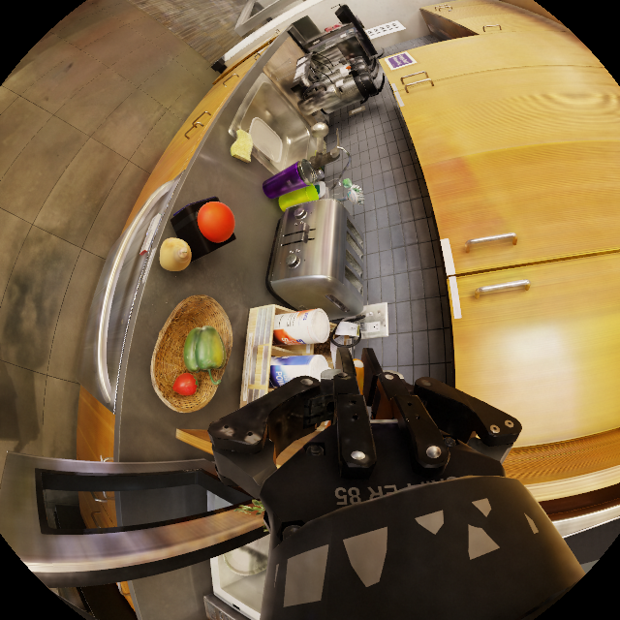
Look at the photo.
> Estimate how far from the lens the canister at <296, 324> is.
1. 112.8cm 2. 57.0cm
2. 57.0cm
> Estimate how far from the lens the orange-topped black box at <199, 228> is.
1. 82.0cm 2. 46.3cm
2. 46.3cm
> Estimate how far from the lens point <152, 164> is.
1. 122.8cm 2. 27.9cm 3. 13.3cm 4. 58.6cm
1. 122.8cm
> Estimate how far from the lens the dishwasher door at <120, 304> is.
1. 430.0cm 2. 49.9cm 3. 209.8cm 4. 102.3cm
2. 49.9cm
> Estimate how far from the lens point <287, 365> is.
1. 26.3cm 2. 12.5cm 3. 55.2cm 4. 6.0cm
3. 55.2cm
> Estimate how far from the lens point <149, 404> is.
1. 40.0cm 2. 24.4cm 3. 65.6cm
1. 40.0cm
